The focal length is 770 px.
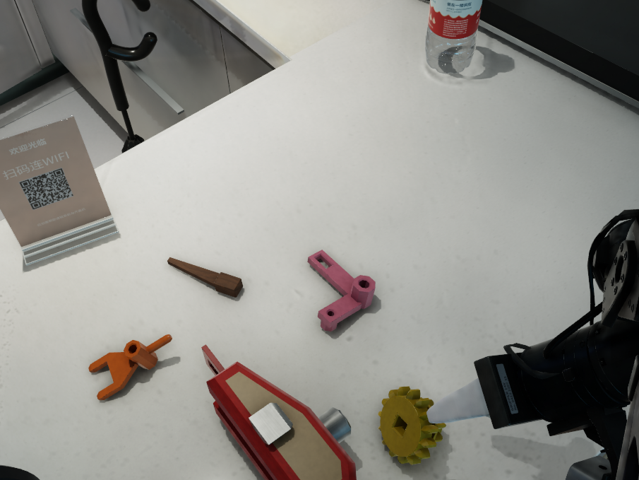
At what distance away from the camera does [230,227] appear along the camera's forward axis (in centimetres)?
85.1

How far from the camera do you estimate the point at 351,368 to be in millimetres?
741

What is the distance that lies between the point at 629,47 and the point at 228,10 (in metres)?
0.542

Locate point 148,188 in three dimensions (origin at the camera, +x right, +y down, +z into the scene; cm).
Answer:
(-19.9, -6.0, 89.0)

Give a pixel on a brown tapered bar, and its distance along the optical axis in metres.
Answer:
[230,286], 0.784 metres

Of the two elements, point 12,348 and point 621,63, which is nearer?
point 12,348

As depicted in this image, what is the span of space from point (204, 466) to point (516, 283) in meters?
0.362

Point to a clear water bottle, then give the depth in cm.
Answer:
(455, 15), 91.7 cm

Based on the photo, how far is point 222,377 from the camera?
25.57 inches

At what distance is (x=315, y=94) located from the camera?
0.980 meters

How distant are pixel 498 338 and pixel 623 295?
311 millimetres

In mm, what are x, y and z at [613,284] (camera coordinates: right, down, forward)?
(179, 27, 469)

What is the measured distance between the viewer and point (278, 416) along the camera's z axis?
2.025 feet

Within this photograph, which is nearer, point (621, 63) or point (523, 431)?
point (523, 431)

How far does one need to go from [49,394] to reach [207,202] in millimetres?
271

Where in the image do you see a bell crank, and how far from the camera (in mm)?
[357, 287], 762 mm

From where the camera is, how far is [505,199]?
2.834 feet

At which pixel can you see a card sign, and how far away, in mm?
[42,215], 813 mm

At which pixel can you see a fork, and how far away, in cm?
(135, 350), 73.2 cm

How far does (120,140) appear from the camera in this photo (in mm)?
2146

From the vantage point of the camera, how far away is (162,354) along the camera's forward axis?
0.756m

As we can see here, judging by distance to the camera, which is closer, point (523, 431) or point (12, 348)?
point (523, 431)

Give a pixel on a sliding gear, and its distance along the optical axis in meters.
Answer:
[401,404], 0.666 meters
